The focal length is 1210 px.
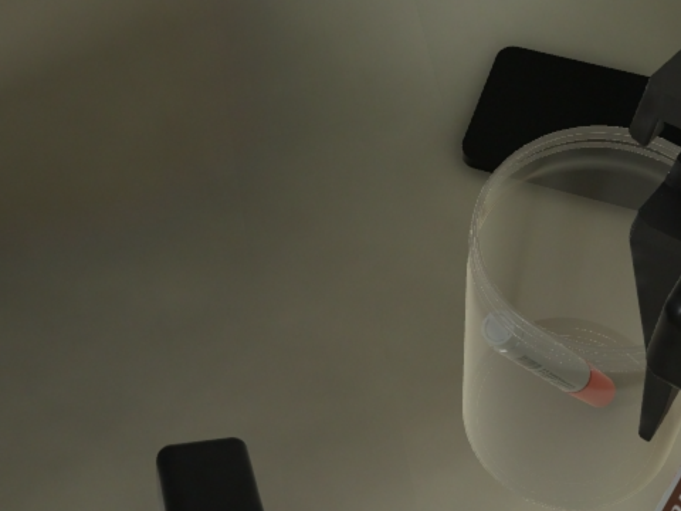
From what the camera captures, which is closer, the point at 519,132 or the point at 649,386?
the point at 649,386

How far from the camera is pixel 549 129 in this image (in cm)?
67.1

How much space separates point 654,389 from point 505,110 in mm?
395

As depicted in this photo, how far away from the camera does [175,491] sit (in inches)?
11.15

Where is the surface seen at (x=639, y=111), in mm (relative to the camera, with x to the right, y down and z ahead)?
(64, -31, 261)

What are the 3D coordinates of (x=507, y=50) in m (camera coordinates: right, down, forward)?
(0.096, -0.119, 0.703)

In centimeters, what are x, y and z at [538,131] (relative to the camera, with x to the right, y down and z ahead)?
(10.9, -6.9, 67.2)

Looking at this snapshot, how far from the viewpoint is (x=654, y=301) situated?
280 millimetres

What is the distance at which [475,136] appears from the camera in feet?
2.21

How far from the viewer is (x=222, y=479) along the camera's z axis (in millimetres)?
287

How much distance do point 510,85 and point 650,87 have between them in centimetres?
43.7

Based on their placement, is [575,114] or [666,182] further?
[575,114]

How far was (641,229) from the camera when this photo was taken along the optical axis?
0.27m

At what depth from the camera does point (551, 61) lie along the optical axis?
2.283ft

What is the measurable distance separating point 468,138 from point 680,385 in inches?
18.97

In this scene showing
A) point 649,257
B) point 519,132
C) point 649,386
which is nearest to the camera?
point 649,257

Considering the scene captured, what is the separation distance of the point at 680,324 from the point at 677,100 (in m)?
0.08

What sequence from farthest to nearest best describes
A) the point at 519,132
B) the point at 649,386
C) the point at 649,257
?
the point at 519,132 > the point at 649,386 > the point at 649,257

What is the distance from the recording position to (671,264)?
0.27 meters

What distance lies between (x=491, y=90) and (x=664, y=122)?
1.401 ft

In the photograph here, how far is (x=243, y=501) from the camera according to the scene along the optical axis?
0.925 feet

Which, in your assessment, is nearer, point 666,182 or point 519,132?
point 666,182
